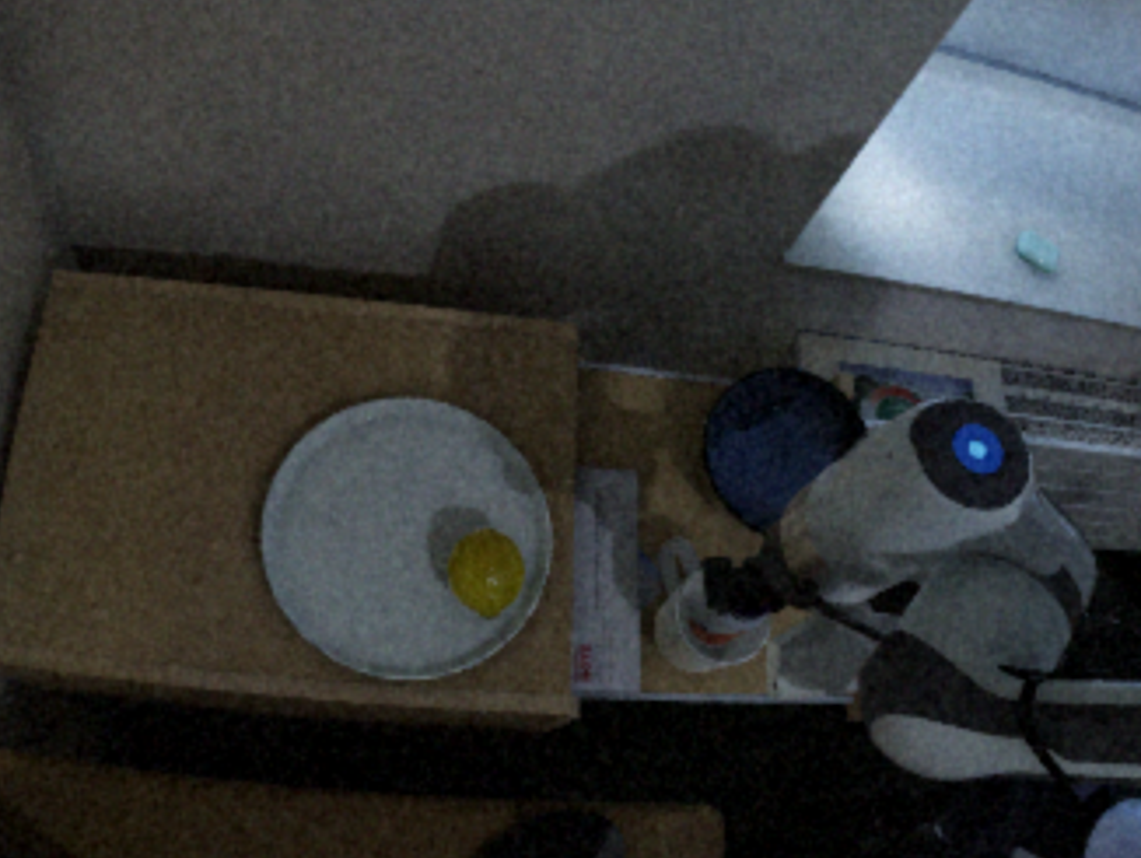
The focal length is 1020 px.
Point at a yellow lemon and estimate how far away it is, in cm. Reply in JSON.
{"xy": [498, 586], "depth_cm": 85.2}
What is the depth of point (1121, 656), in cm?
106.8
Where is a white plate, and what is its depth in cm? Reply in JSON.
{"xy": [344, 558], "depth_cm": 87.5}
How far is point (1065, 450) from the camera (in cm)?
132.2
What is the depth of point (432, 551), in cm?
90.1
